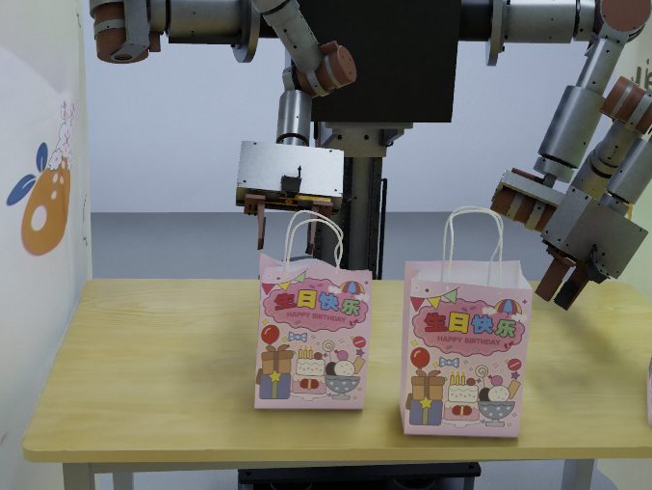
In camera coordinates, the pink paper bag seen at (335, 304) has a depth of 1.2 metres.
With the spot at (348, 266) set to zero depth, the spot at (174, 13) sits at -0.5 metres.
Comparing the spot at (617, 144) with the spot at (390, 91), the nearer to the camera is the spot at (617, 144).
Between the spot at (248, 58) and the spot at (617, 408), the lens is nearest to the spot at (617, 408).
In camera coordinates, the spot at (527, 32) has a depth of 1.6 metres.
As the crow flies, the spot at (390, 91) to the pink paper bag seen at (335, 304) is 0.5 metres.
